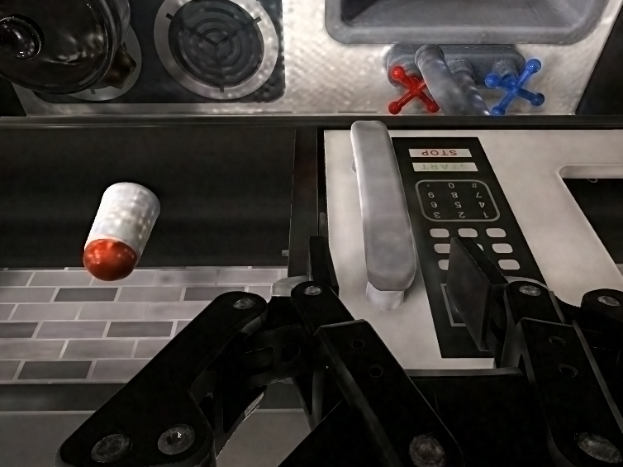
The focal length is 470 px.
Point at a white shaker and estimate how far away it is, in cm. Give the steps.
Pixel: (127, 221)
Edges: (103, 280), (138, 184)
Span in the image = √((138 - 103)² + (280 - 184)²) = 102 px
Actual span ≈ 6.2 cm
Distance = focal length × actual span / span in the image = 470 × 6.2 / 102 = 28.6 cm
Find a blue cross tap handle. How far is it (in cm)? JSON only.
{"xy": [491, 79], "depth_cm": 41.0}
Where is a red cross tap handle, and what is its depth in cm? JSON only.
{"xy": [409, 83], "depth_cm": 41.2}
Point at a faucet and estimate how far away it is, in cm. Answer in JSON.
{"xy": [456, 94], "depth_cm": 31.1}
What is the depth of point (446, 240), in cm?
20.4
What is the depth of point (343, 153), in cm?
25.0
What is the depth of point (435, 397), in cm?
8.7
